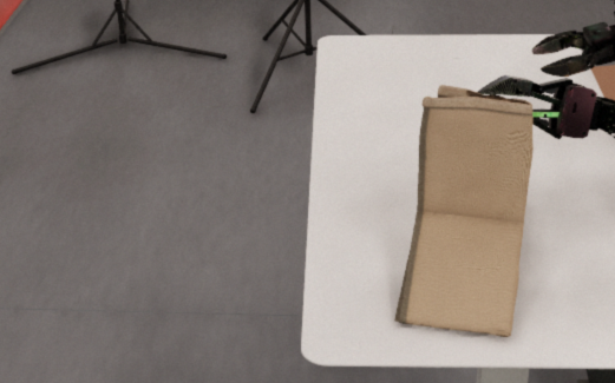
So how far away from us is the long tan folded strip at [489, 154] in this picture? Roughly is fine.
Approx. 1.6 metres
How far does the camera sit from the spot at pixel [327, 265]? Roughly is fine.
Approx. 1.7 metres
I want to know how far the spot at pixel [80, 269] is from the spot at pixel [327, 265]. Roughly is fine.
Approx. 1.6 metres
Which is at less depth: the spot at pixel [333, 252] or the spot at pixel [148, 305]?
The spot at pixel [333, 252]
Say the depth of the spot at pixel [534, 365]. Roughly is fine.
Approx. 1.5 metres
